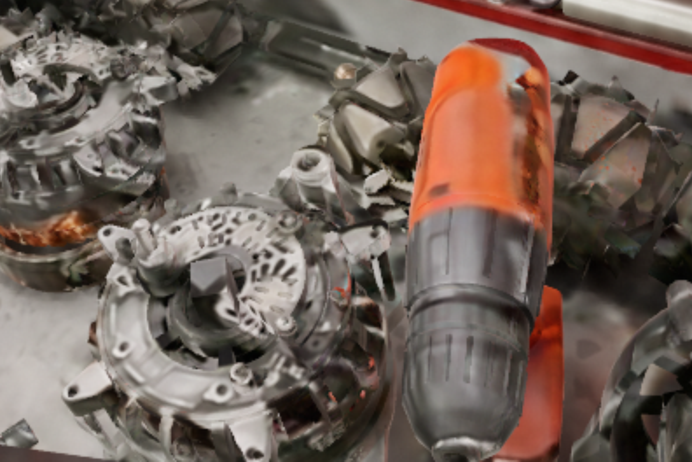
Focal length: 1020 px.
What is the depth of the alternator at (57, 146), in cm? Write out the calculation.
Actual size ≈ 13.9 cm
Edge pixels: (41, 246), (76, 31)
Size in pixels = sqrt((76 - 41)^2 + (246 - 31)^2) = 218 px
Distance = focal length * actual size / size in pixels = 1020 * 13.9 / 218 = 65.0 cm
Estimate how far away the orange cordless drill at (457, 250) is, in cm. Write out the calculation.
Actual size ≈ 4.7 cm
Edge pixels: (405, 250), (550, 250)
Size in pixels = 550 - 405 = 145 px
Distance = focal length * actual size / size in pixels = 1020 * 4.7 / 145 = 33.1 cm
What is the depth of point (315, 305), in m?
0.409
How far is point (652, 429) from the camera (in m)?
0.479
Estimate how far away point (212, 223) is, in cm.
45.2
